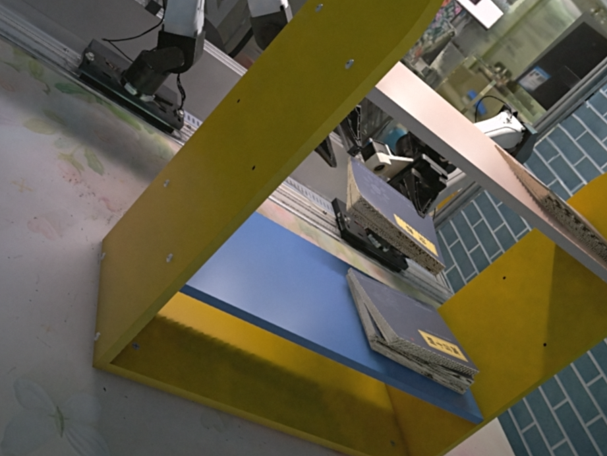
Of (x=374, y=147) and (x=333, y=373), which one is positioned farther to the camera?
(x=374, y=147)

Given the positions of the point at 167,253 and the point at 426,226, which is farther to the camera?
the point at 426,226

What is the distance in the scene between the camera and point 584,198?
922 millimetres

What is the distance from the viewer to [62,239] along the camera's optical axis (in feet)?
2.574

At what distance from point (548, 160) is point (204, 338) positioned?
43.47 inches

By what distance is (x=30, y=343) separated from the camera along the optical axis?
0.653 m

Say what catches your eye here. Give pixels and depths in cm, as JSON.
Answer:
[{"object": "blue book", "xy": [374, 332], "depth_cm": 80.8}, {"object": "yellow shelf", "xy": [234, 350], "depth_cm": 85.0}]

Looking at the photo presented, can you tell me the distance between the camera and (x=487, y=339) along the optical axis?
948mm

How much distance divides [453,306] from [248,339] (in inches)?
13.17

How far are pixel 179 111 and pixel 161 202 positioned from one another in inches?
18.76

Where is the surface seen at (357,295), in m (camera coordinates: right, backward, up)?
(0.071, -0.865, -0.089)

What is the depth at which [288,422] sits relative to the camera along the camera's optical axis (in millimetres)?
827

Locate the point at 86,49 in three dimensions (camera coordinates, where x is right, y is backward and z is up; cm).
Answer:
(-36.6, -110.4, 30.1)

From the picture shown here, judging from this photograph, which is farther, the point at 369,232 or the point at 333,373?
the point at 369,232

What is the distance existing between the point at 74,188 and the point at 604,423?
1.004 meters

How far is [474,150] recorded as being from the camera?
2.203 feet

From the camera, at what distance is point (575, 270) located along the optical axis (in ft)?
2.906

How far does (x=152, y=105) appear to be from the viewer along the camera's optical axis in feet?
3.728
